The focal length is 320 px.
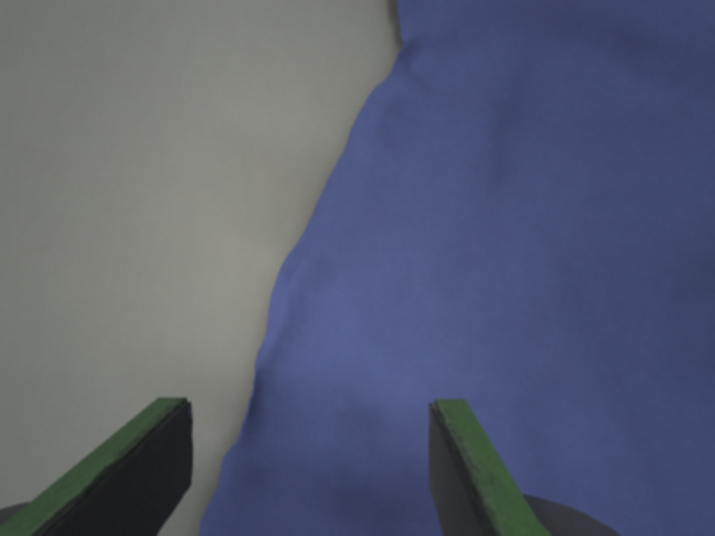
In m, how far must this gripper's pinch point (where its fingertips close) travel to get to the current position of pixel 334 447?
0.087

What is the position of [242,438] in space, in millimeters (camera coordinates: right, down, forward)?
(-56, 83, 153)

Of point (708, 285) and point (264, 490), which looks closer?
point (264, 490)

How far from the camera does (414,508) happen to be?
5.88 inches

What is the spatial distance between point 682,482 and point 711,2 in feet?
0.878

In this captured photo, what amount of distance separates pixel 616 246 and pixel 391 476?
0.554 feet

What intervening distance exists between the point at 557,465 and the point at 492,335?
0.074 m

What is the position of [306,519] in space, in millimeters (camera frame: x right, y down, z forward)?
(-25, 123, 155)

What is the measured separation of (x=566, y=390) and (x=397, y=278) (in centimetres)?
10.3

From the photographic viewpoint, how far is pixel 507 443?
155mm

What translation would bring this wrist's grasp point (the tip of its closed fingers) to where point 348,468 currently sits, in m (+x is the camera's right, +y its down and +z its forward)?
(0.007, 0.055, 0.072)

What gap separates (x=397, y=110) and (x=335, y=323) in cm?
12.0

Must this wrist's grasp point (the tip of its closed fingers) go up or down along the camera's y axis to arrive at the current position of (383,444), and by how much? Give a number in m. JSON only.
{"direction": "down", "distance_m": 0.043}

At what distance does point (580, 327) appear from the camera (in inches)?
6.50

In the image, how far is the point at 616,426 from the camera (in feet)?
0.523

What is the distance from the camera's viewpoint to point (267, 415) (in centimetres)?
16.0

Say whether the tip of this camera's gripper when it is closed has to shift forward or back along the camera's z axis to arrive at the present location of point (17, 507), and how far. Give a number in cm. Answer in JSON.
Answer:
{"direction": "back", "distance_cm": 3.3}

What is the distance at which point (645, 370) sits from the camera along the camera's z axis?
0.553 ft

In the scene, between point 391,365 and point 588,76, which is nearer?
point 391,365

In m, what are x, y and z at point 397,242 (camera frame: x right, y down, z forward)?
(0.020, -0.013, 0.162)

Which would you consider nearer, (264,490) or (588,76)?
(264,490)

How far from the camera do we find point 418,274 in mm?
160

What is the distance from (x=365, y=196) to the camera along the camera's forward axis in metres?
0.164

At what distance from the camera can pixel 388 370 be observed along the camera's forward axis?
156 millimetres

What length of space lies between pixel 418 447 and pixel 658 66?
9.86 inches
